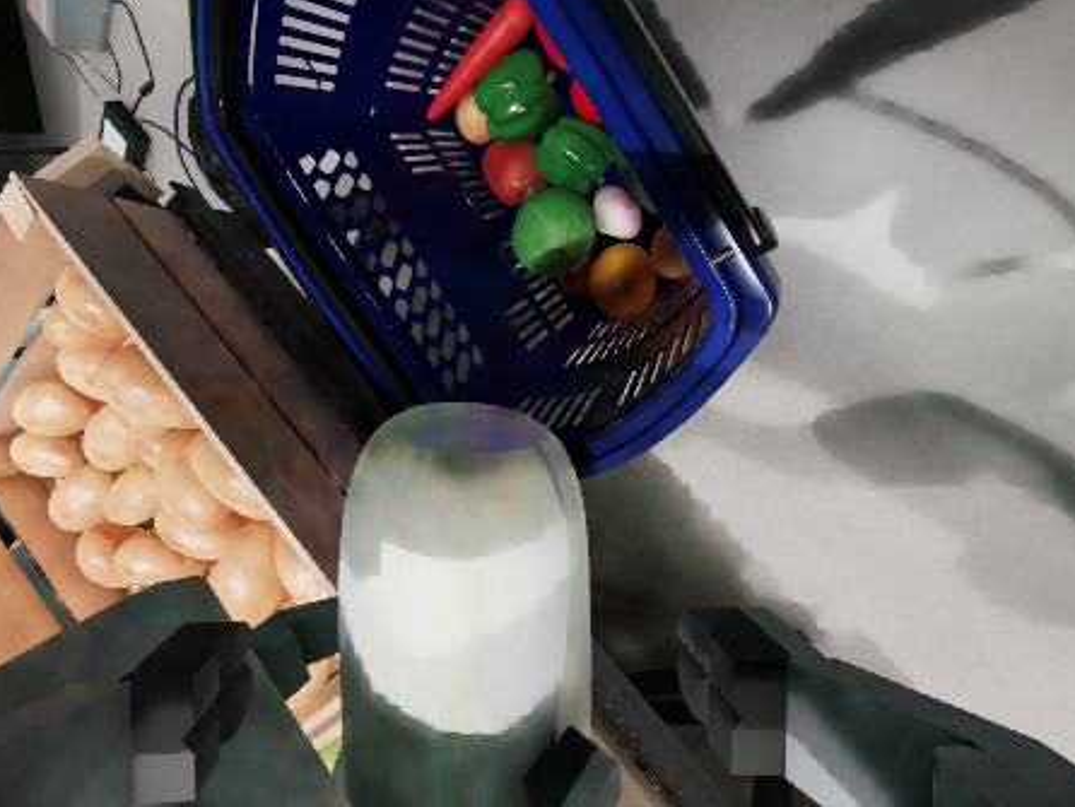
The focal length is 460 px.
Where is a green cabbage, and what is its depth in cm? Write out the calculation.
Pixel: (548, 246)
Edges: (534, 271), (575, 190)
Apparent span = √((575 - 534)² + (271 - 190)²) = 91 px
Physical span ≈ 10.1 cm
Depth = focal length · physical span / apparent span = 460 · 10.1 / 91 = 51.1 cm
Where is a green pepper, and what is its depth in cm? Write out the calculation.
Pixel: (533, 104)
Edges: (486, 125), (551, 70)
Apparent span = √((551 - 486)² + (125 - 70)²) = 85 px
Physical span ≈ 9.1 cm
Depth = focal length · physical span / apparent span = 460 · 9.1 / 85 = 49.2 cm
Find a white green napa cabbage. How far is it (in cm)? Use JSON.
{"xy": [480, 574], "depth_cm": 9.4}
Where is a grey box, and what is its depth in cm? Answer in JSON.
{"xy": [83, 8], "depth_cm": 97.3}
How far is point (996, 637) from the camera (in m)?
0.540
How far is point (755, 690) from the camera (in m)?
0.068
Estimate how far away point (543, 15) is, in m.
0.235
